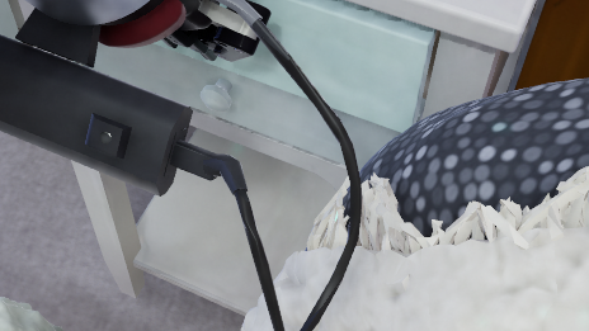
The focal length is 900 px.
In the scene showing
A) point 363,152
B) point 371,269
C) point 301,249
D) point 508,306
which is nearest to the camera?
point 508,306

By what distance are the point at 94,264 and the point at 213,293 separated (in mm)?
209

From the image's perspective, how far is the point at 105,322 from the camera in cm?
113.0

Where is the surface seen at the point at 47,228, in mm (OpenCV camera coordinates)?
(-333, 86, 1202)

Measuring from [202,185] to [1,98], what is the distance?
72.4cm

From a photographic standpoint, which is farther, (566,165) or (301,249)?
(301,249)

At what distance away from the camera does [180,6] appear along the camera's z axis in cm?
43.8

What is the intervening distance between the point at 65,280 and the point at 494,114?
82.1 centimetres

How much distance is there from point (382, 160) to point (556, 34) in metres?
0.25

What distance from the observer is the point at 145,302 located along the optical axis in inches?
45.14

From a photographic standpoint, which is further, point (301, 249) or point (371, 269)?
point (301, 249)

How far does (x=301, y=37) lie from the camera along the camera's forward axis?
0.56 m

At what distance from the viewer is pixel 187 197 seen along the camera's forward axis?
112.3 cm

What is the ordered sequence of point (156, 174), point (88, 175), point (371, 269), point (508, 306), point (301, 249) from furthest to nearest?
point (301, 249) > point (88, 175) > point (371, 269) > point (156, 174) > point (508, 306)

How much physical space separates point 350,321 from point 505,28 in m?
0.18

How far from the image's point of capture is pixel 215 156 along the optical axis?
0.40 m

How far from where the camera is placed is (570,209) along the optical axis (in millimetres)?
368

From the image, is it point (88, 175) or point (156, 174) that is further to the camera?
point (88, 175)

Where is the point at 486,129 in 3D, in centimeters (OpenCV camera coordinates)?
(9.5, -1.8, 45.8)

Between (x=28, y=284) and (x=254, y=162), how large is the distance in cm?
33.4

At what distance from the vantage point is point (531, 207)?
414 millimetres

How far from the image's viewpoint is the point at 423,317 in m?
0.38

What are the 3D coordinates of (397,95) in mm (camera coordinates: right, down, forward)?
(64, -44, 568)
